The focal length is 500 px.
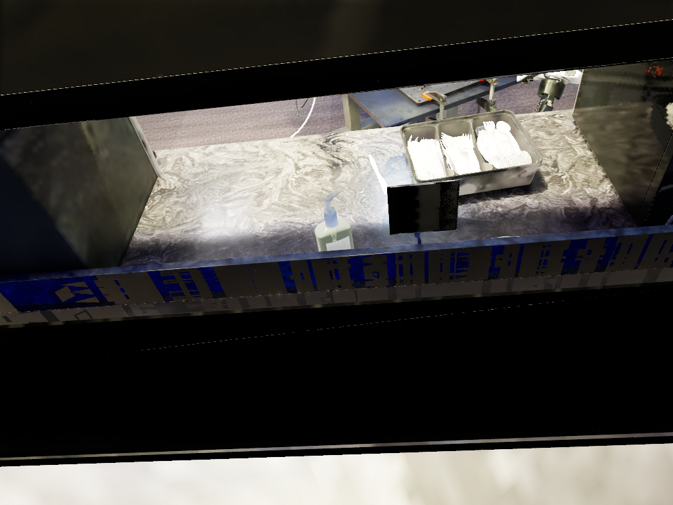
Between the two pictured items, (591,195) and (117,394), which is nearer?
(591,195)

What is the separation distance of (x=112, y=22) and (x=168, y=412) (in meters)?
1.17

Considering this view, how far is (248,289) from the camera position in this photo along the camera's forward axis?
1060 mm

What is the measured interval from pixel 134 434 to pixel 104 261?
0.77 meters

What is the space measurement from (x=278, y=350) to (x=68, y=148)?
2.137ft

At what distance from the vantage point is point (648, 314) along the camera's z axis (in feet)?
3.63

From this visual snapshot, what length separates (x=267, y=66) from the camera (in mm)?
698

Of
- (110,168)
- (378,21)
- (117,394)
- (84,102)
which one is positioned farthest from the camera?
(117,394)

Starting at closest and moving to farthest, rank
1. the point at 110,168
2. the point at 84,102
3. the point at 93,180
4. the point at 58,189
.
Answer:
the point at 84,102 → the point at 58,189 → the point at 93,180 → the point at 110,168

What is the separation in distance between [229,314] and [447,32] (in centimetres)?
74.5

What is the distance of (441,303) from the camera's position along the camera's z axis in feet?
3.56

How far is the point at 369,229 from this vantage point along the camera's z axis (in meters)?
1.17

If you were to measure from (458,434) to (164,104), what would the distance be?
1.34 meters

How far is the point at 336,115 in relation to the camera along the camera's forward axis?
122.39 inches

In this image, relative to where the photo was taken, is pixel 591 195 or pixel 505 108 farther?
pixel 505 108

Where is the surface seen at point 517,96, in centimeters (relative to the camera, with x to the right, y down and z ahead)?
(109.7, -94.6, 300.1)

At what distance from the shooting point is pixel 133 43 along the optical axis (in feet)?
2.22

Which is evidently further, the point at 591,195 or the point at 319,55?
the point at 591,195

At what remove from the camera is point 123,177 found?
4.080 feet

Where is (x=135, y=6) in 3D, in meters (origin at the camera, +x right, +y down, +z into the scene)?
(-0.260, -0.318, 0.641)

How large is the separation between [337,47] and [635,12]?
0.39 m

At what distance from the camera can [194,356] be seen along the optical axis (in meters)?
1.26

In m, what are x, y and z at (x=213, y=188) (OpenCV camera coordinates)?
(-0.337, -0.176, 1.364)
